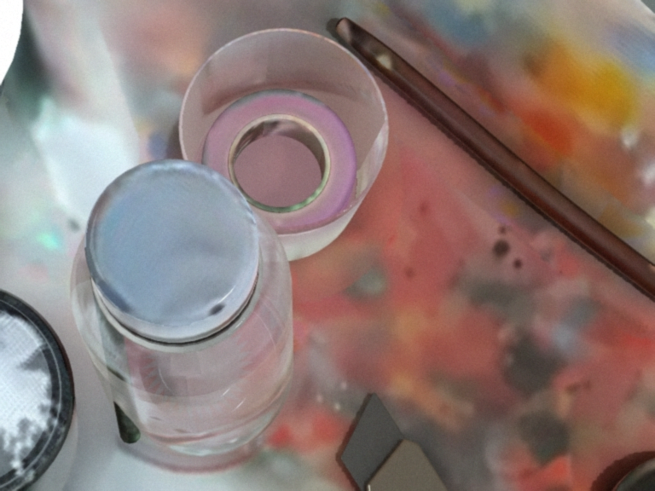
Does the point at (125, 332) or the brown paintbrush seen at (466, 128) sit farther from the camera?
The brown paintbrush seen at (466, 128)
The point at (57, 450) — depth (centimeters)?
~63.7 cm
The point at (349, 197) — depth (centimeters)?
~69.2 cm
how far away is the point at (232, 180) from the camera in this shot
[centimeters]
~68.9 cm
